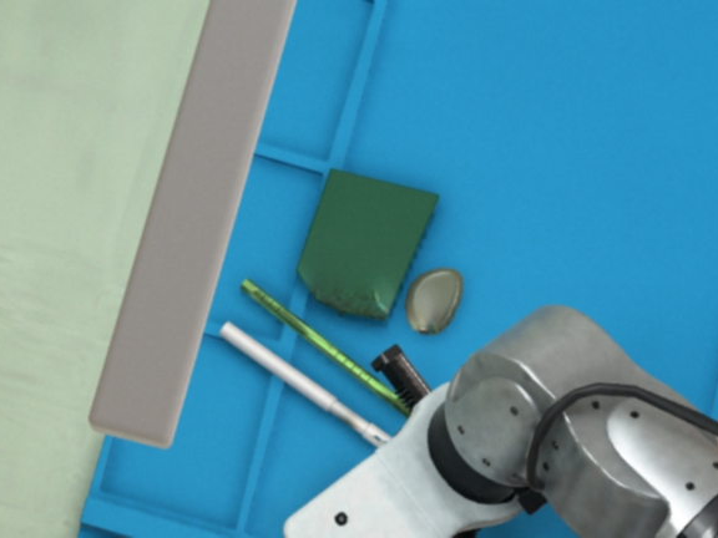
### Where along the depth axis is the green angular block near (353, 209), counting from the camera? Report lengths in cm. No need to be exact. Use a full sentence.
The green angular block near (353, 209) sits 134 cm from the camera.

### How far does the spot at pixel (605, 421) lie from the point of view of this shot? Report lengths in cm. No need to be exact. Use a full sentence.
In camera coordinates, the spot at pixel (605, 421) has a depth of 105 cm.

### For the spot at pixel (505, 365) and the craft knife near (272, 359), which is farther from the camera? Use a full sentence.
Comparing how far the spot at pixel (505, 365) and the craft knife near (272, 359) are from the camera, the farther is the craft knife near (272, 359).

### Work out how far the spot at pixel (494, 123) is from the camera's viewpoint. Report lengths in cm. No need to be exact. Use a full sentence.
Looking through the camera, the spot at pixel (494, 123) is about 137 cm away.

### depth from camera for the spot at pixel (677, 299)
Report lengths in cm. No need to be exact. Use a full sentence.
The camera sees the spot at pixel (677, 299) at a depth of 134 cm.

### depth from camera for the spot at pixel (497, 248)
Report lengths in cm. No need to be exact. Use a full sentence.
The spot at pixel (497, 248) appears at a camera distance of 135 cm.

